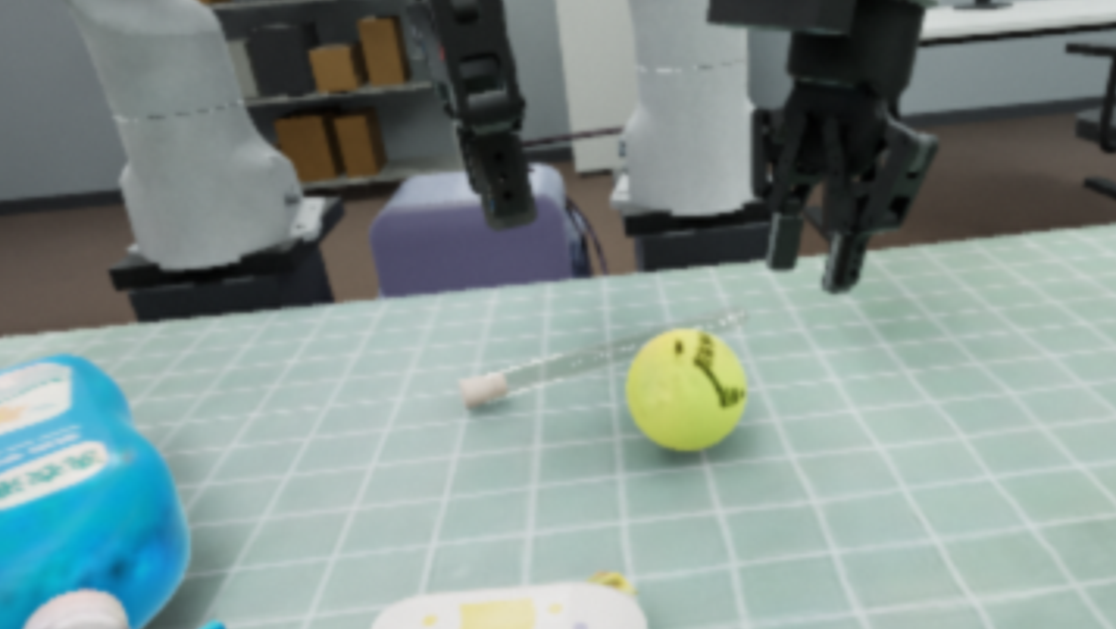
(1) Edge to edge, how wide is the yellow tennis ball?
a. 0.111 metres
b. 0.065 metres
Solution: b. 0.065 metres
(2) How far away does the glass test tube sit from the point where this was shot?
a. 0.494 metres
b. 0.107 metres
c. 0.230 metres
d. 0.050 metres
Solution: a. 0.494 metres
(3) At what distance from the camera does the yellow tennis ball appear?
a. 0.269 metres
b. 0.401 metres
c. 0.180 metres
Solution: b. 0.401 metres
